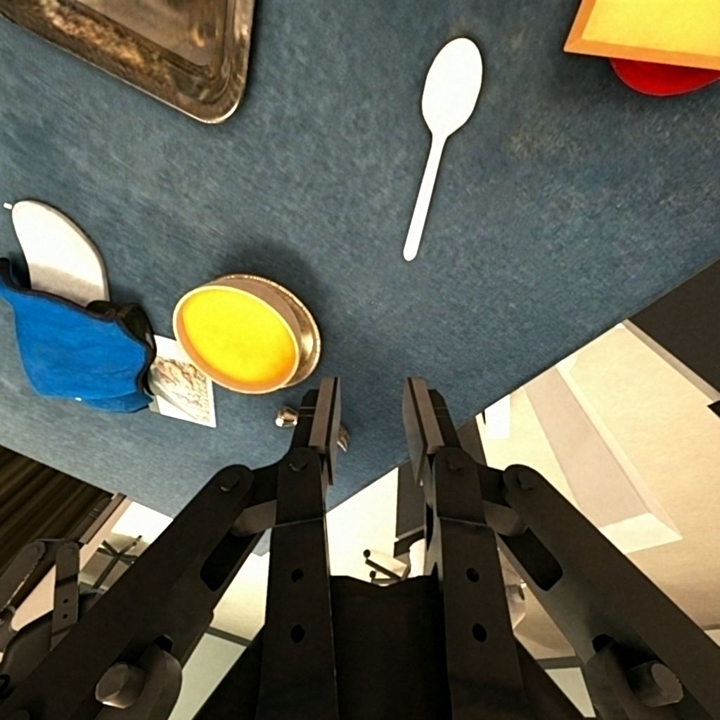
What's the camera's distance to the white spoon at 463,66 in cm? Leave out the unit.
18.8

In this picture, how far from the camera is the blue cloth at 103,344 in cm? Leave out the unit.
33.5

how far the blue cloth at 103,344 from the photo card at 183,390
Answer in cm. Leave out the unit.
10.3

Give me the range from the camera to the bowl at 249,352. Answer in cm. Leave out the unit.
29.7

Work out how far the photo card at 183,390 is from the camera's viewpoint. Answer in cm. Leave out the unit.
40.4

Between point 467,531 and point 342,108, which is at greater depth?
point 342,108

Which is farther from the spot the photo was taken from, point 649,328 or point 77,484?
point 77,484

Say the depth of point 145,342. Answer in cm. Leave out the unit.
34.1

